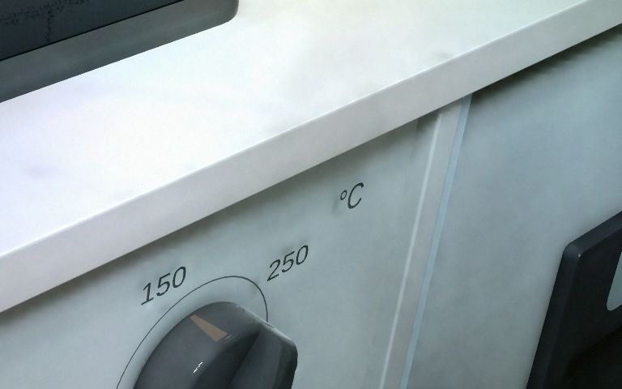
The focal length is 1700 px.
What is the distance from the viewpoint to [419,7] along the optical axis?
0.408 metres

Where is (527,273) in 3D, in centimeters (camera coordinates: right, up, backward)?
(6.4, -2.3, -50.2)

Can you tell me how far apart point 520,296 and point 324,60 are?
153 mm

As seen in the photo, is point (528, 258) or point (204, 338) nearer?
point (204, 338)

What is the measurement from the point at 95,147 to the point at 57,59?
29 mm

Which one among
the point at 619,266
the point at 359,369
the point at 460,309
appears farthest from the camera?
the point at 619,266

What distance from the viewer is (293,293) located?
40.1 centimetres

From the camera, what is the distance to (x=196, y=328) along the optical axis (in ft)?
1.193

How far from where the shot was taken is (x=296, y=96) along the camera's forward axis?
361 mm

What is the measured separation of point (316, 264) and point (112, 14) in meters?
0.078

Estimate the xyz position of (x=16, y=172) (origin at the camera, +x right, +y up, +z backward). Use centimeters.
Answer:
(-5.5, 0.4, -32.0)

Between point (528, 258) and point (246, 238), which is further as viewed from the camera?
point (528, 258)

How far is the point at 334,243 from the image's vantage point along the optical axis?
0.405m

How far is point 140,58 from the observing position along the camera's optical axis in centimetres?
36.5

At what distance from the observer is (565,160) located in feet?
1.596

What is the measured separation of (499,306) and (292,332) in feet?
0.349

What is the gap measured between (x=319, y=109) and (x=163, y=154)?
0.041 meters

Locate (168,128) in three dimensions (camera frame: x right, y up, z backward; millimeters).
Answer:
(-29, 13, -342)

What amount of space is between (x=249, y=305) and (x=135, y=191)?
0.244ft

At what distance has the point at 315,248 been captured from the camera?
399mm

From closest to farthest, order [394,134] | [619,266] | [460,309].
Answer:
[394,134] < [460,309] < [619,266]

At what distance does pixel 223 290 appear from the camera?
376 mm

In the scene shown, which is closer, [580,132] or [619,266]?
[580,132]
